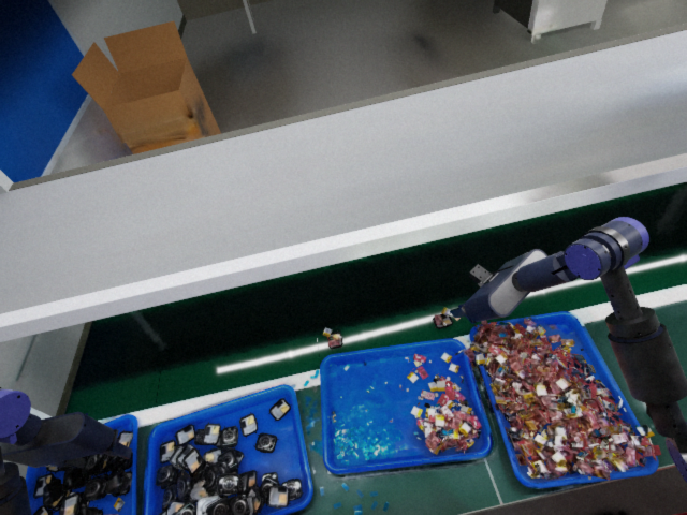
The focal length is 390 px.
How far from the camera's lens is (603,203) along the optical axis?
44.25 inches

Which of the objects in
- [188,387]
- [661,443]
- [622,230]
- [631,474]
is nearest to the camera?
[622,230]

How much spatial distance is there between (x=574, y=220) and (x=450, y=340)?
1.778 ft

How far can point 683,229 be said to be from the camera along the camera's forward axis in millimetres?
1025

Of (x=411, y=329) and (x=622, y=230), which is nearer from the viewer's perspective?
(x=622, y=230)

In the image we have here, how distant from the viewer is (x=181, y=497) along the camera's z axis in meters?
0.765

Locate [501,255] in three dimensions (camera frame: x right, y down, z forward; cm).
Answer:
(43.0, -0.4, 106.2)

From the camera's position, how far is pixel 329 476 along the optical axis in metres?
0.785

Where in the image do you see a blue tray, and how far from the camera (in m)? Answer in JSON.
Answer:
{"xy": [353, 377], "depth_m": 0.896}

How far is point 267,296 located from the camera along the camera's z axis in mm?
1099

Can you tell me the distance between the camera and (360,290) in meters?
1.063

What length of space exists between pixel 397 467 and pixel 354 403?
15.7cm

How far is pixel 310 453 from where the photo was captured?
81.8 centimetres

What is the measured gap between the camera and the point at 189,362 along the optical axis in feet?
3.289

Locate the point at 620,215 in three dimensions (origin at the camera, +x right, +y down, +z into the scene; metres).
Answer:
(0.771, -0.118, 1.087)

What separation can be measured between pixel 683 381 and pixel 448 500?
17.14 inches

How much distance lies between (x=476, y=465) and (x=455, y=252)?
538 millimetres

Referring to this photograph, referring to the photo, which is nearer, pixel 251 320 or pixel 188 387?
pixel 188 387
